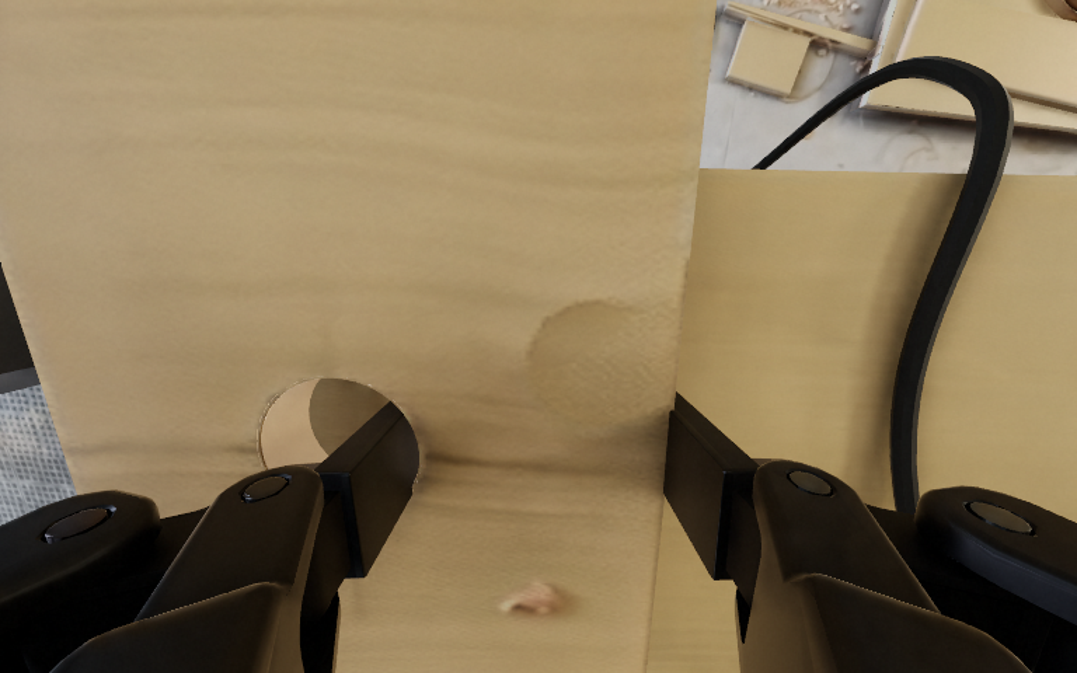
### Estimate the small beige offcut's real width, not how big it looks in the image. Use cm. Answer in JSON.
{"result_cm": 16.3}

